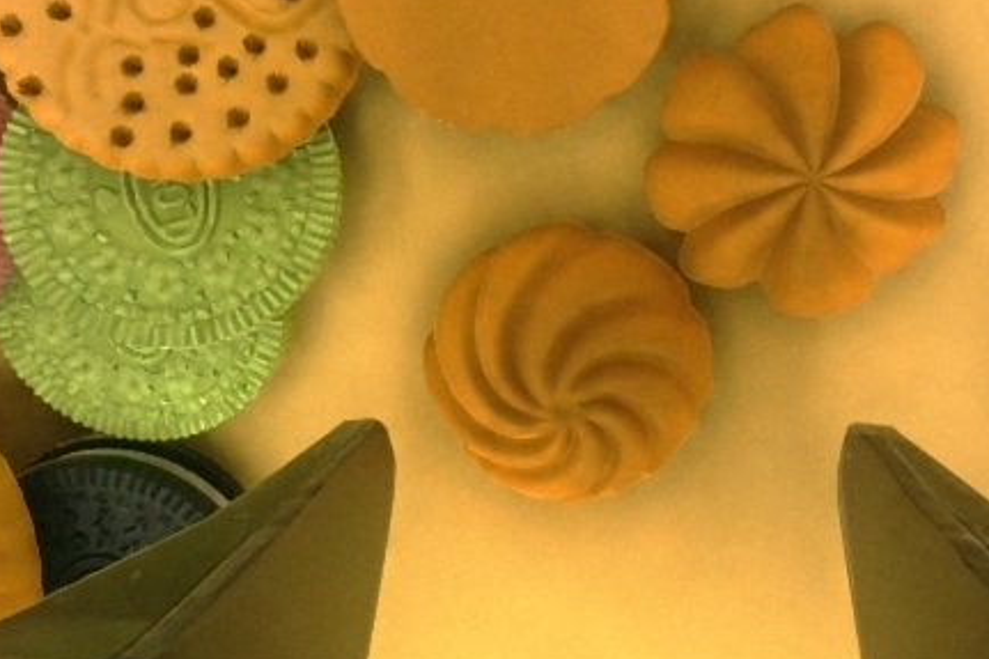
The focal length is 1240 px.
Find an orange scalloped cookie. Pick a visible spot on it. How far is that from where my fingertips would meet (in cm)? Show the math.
Where the fingertips would meet: at (612, 417), depth ≈ 14.6 cm
Orange scalloped cookie: at (533, 343), depth ≈ 17.0 cm
Ahead = object depth - fingertip depth = 17.0 - 14.6 = 2.4 cm
Right of the fingertips ≈ -1.1 cm
Down from the fingertips ≈ -0.8 cm
Straight-line distance = sqrt(ahead^2 + right^2 + down^2) = sqrt(2.4^2 + (-1.1)^2 + (-0.8)^2) = 2.8 cm
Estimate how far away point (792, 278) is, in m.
0.170
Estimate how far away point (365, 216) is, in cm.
18.3
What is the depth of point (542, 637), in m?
0.203
